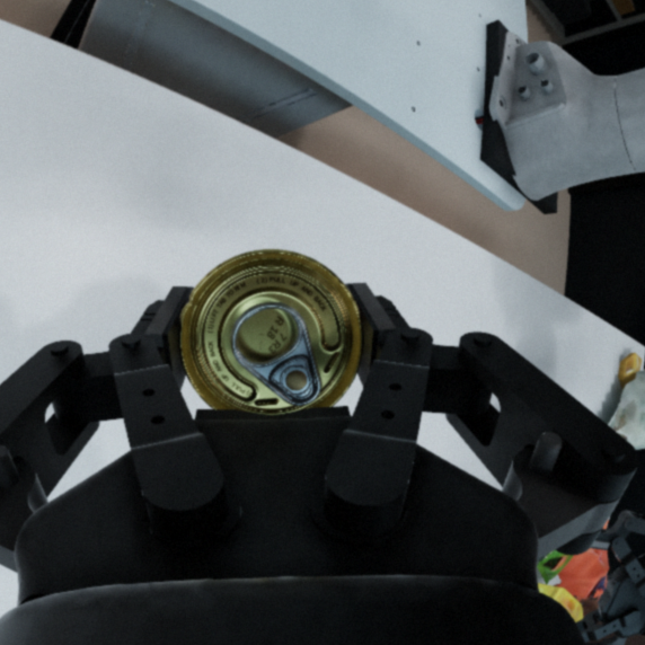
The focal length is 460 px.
pixel (623,132) farther than the food can at (311,339) by (mm) ... 233
more distant: pixel (250,74) or pixel (595,420) ... pixel (250,74)
camera proximity pixel (243,50) vs pixel (112,264) ... pixel (112,264)
estimated depth of pixel (351,79) (mm) ... 344
camera-to-pixel (204,244) distance (mm) ... 275
